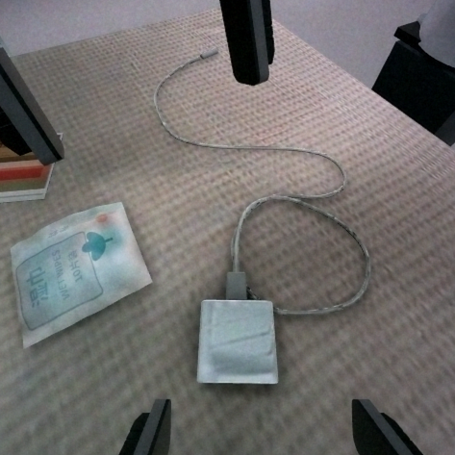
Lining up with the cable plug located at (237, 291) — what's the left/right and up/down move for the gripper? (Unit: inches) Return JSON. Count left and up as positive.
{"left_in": 0.3, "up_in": 1.5}
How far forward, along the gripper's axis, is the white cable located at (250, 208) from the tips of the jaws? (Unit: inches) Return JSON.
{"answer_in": 4.5}
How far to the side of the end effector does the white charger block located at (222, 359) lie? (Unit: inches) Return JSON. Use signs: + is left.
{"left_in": 0.8}
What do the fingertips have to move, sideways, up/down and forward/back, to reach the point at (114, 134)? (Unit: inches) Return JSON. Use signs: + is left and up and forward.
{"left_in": 5.9, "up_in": 7.6, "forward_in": 6.8}
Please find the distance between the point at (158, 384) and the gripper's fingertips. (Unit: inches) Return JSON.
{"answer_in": 3.5}
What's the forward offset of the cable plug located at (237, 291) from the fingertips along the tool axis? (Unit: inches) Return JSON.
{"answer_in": 2.8}
